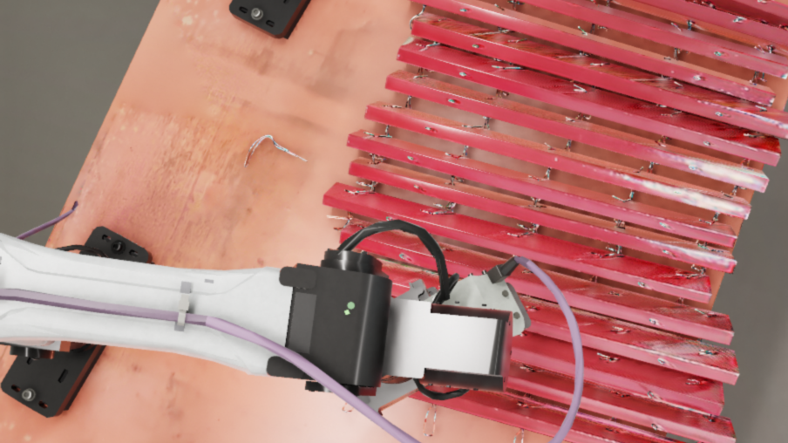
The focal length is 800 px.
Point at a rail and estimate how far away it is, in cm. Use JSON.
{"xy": [386, 210], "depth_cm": 81.8}
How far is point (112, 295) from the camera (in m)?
0.429
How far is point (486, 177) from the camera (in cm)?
81.2
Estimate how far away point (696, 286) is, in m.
0.792
